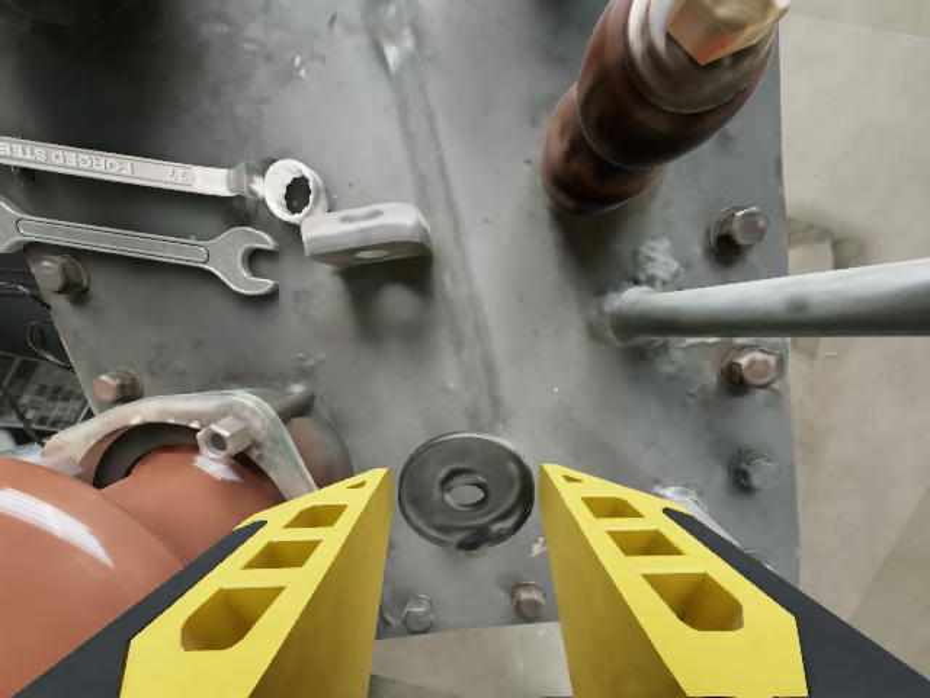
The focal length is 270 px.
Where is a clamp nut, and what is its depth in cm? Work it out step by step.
Position in the image: (233, 435)
Edges: (214, 423), (233, 455)
Size in pixels = √((233 - 214)² + (455 - 423)²) = 37 px
True size ≈ 1.4 cm
Distance from the camera = focal length · true size / size in pixels = 270 · 1.4 / 37 = 10.2 cm
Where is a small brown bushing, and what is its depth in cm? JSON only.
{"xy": [704, 55], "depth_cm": 6.3}
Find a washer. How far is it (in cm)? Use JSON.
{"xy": [487, 543], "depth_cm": 9.7}
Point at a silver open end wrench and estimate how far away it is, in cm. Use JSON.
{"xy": [13, 229], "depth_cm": 15.1}
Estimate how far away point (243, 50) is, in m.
0.133
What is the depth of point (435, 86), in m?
0.131
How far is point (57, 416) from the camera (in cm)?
43.2
